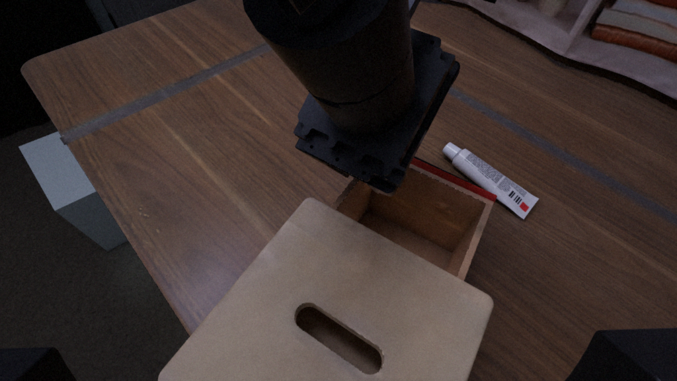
Question: Between the white tube located at (508, 194) and point (58, 280), how far is it, in mm?
Answer: 1493 mm

Question: In this picture, how far from the camera is point (102, 367), in mm?
Answer: 1046 mm

Question: Of point (58, 280) and the white tube located at (508, 194), which is a longer way from the camera?
Answer: point (58, 280)

Question: Pick the farther one: point (127, 263) or point (463, 230).
Answer: point (127, 263)

